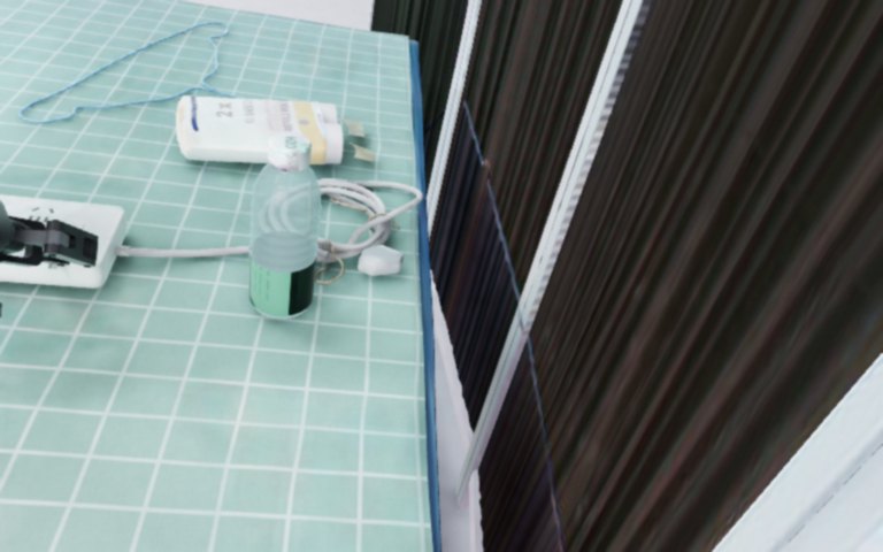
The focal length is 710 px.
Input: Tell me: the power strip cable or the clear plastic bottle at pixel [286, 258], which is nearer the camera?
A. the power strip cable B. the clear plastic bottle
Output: B.
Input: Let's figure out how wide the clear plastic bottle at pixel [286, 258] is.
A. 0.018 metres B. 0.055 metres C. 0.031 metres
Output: B.
